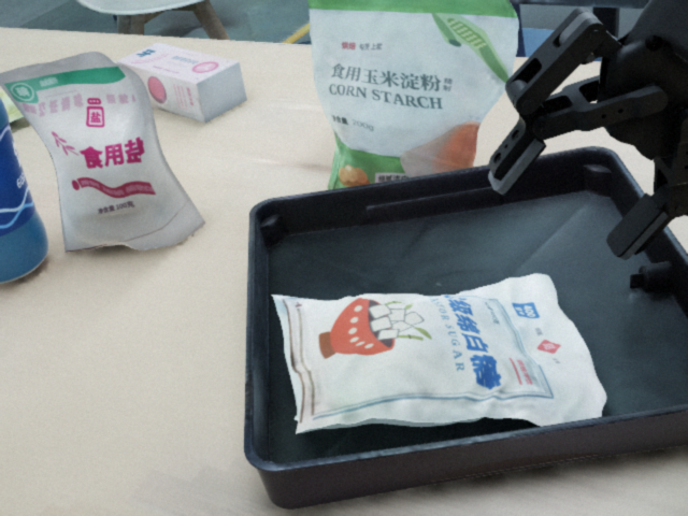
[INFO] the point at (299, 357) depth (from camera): 50.8 cm
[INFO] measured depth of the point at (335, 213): 68.2 cm
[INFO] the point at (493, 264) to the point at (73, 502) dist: 31.6 cm
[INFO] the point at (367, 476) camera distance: 46.2 cm
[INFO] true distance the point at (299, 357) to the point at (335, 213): 19.8 cm
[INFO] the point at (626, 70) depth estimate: 45.7 cm
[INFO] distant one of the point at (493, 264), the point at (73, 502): The point at (493, 264)
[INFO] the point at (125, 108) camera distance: 65.1 cm
